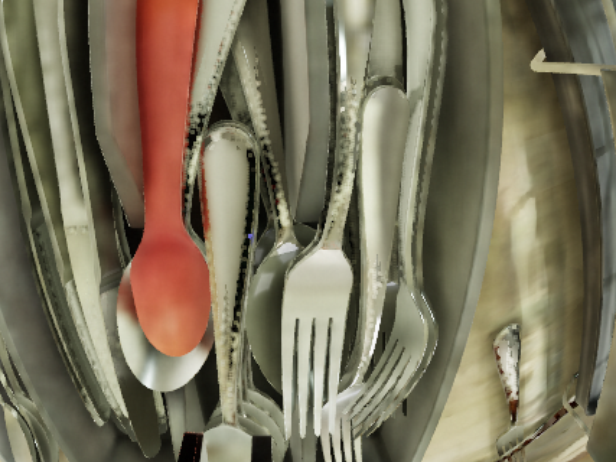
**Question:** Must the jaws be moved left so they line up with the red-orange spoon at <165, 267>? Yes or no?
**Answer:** yes

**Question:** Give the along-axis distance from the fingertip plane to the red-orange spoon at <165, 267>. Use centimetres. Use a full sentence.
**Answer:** The along-axis distance from the fingertips to the red-orange spoon at <165, 267> works out to 3.9cm.

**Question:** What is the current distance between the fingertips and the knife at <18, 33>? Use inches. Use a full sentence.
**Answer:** The knife at <18, 33> is located 6.6in from the end effector's fingertips.

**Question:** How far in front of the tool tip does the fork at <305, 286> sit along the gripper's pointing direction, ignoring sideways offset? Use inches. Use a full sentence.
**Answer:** To be level with the fork at <305, 286>, the gripper must still advance 1.3in.

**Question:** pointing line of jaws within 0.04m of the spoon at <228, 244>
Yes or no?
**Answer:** no

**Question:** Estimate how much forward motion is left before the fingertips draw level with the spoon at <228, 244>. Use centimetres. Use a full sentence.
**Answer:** Along the tool axis, the spoon at <228, 244> sits beyond the tool tip by 3.0cm.

